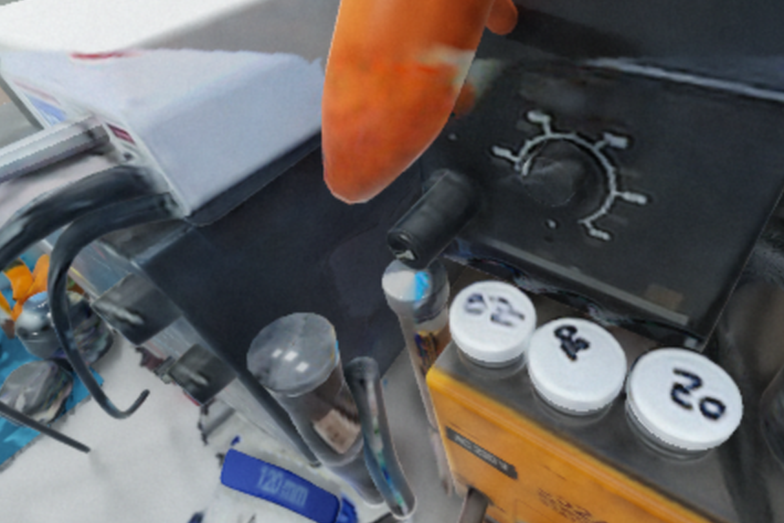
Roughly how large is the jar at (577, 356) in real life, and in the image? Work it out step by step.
True size ≈ 3.3 cm
Opposite edges: (549, 414), (596, 321)
Size in pixels = √((596 - 549)² + (414 - 321)²) = 104 px
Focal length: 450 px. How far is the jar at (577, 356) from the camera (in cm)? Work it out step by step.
Depth = focal length · true size / size in pixels = 450 · 3.3 / 104 = 14.3 cm
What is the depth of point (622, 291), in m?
0.15
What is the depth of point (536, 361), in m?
0.14
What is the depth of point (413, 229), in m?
0.14
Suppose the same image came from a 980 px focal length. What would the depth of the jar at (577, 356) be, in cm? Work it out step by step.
Depth = focal length · true size / size in pixels = 980 · 3.3 / 104 = 31.1 cm
